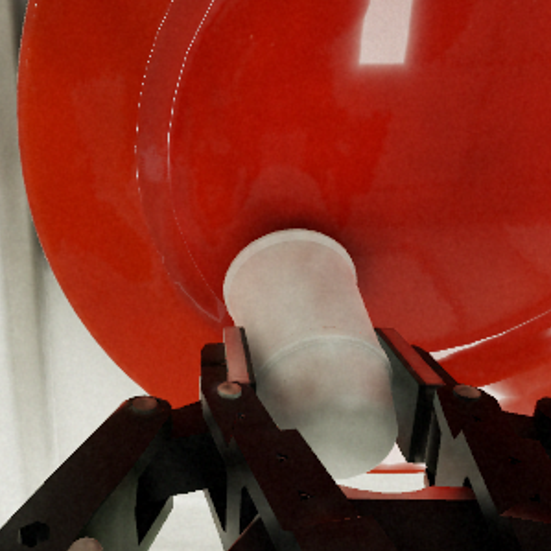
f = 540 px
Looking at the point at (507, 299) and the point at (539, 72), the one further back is the point at (507, 299).
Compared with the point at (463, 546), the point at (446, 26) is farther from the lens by 8cm.
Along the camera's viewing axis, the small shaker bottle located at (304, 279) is 16cm out.
